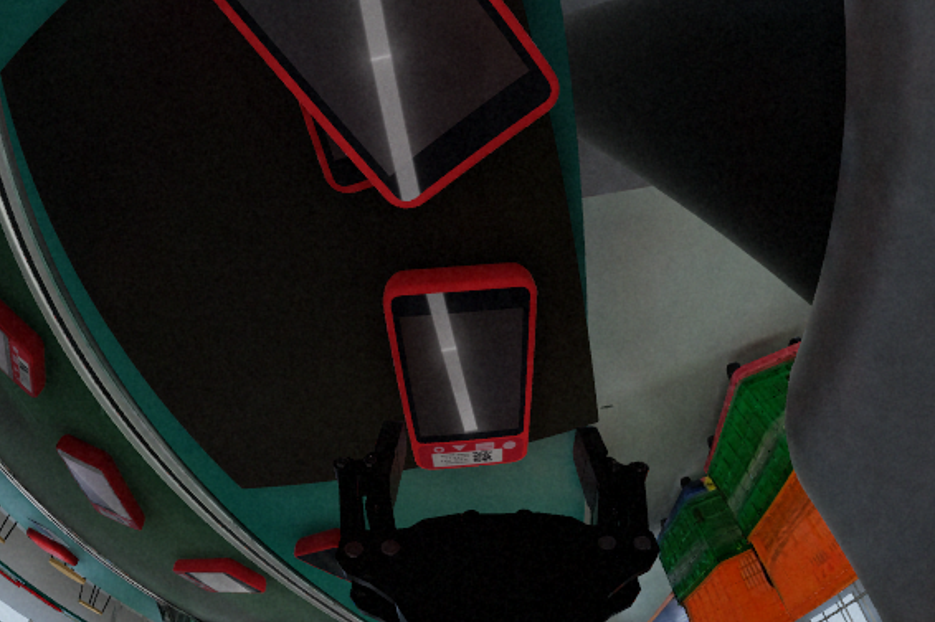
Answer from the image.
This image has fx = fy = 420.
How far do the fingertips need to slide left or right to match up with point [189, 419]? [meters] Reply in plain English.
The lateral offset of point [189, 419] from the gripper fingertips is 0.190m to the left.
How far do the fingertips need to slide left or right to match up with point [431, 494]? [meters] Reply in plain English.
The lateral offset of point [431, 494] from the gripper fingertips is 0.039m to the left.
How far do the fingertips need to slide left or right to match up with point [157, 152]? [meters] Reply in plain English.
The lateral offset of point [157, 152] from the gripper fingertips is 0.144m to the left.
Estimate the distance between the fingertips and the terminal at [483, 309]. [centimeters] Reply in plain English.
From the end effector fingertips to the terminal at [483, 309] it is 5.5cm.
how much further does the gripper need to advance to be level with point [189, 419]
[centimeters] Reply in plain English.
To be level with point [189, 419], the gripper must still advance 4.1cm.
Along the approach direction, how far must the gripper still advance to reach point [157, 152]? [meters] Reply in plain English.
The forward distance from the fingertips along the gripper's pointing direction to point [157, 152] is 0.010m.
